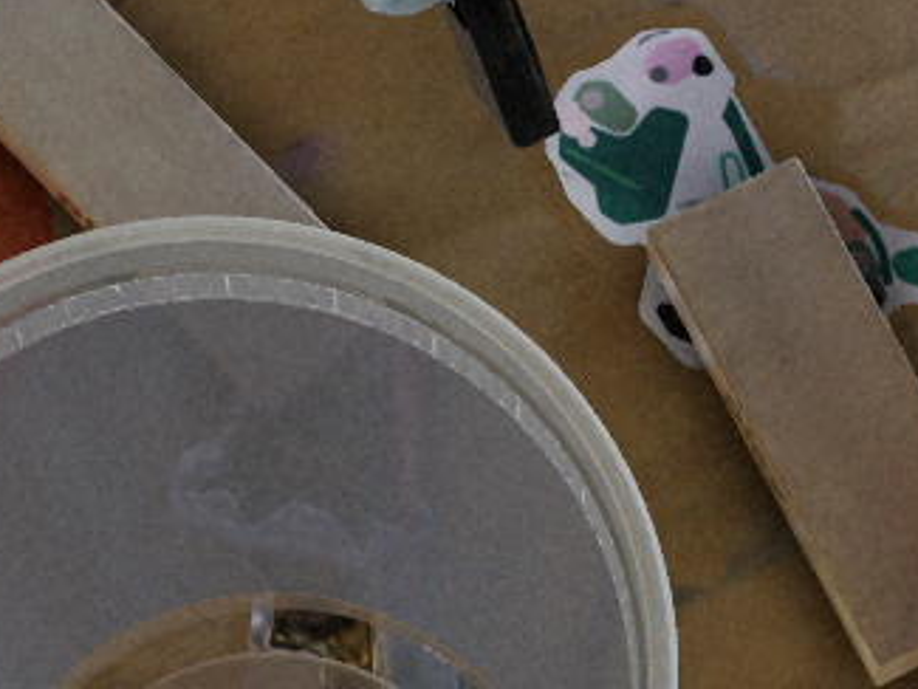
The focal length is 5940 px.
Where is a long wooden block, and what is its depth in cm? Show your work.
Pixel: (52, 111)
Endpoints: (59, 202), (183, 81)
Apparent span = sqrt((183 - 59)^2 + (202 - 81)^2) = 173 px
True span ≈ 2.6 cm
Depth = focal length * true span / apparent span = 5940 * 2.6 / 173 = 89.3 cm
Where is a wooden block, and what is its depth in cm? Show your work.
Pixel: (834, 447)
Endpoints: (757, 462), (917, 376)
Apparent span = sqrt((917 - 757)^2 + (462 - 376)^2) = 182 px
True span ≈ 2.7 cm
Depth = focal length * true span / apparent span = 5940 * 2.7 / 182 = 88.1 cm
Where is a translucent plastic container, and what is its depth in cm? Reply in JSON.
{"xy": [351, 498], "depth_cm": 82.9}
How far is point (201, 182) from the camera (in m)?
0.882
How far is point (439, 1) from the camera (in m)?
0.807
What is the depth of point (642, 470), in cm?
88.0
